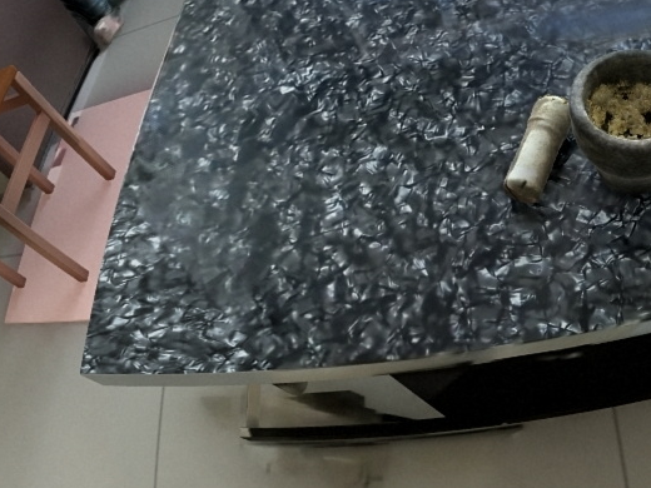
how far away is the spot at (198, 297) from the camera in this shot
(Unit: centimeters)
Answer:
~61.1 centimeters
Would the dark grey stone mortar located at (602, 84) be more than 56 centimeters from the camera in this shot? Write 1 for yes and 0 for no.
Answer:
0
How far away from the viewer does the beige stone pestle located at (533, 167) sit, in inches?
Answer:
~19.0 inches
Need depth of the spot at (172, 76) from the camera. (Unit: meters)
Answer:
~0.817 meters
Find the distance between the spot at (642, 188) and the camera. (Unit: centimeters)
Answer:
~45.2 centimeters
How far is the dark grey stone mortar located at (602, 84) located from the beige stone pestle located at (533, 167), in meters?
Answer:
~0.092 meters
